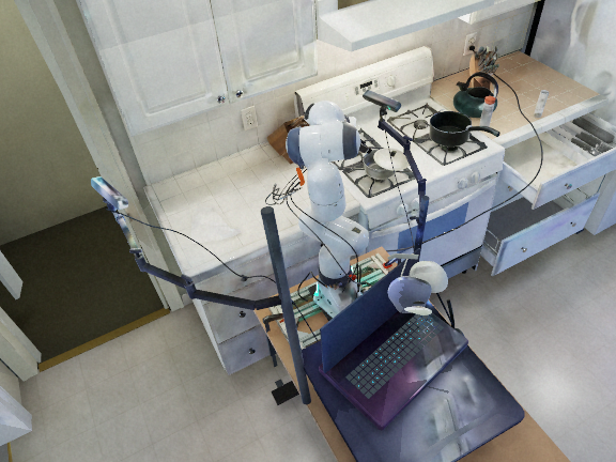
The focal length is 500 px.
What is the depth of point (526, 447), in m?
1.531
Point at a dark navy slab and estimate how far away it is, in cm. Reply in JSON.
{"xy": [464, 390], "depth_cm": 145.4}
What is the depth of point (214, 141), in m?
2.345
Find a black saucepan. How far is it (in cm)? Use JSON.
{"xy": [452, 124], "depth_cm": 243.2}
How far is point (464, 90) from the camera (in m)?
2.536
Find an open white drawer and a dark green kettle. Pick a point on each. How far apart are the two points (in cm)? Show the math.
Open white drawer: at (566, 180), depth: about 230.2 cm
Dark green kettle: at (474, 105), depth: about 245.2 cm
Offset in the image plane: about 53.1 cm
Depth offset = 245.2 - 230.2 = 15.0 cm
Straight-line distance = sqrt(offset in the image plane^2 + depth offset^2) = sqrt(53.1^2 + 15.0^2) = 55.2 cm
